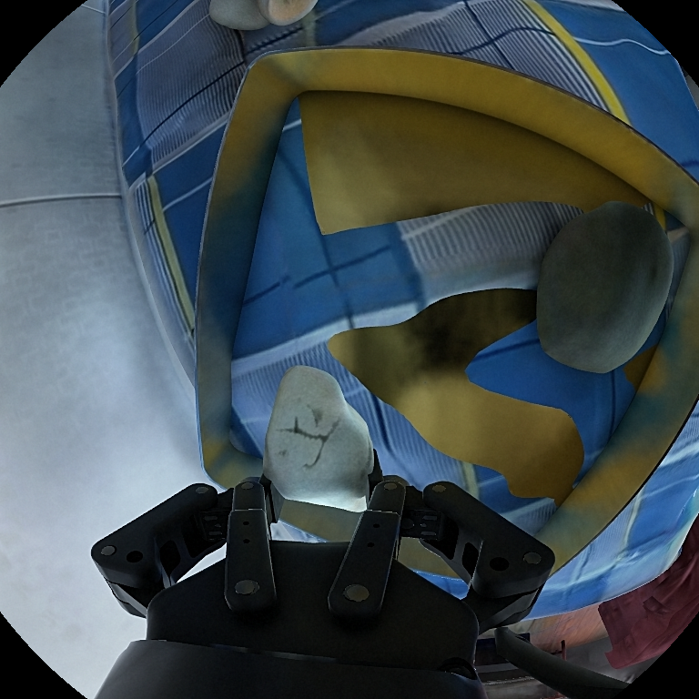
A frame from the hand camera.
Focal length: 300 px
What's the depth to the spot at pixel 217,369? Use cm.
approx. 18.9 cm

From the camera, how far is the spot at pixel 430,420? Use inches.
approx. 7.4 in

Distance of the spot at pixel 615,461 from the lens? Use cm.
approx. 13.7 cm

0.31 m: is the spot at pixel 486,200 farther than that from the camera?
no

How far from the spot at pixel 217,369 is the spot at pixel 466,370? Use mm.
approx. 160 mm

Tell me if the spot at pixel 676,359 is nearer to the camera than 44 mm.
no

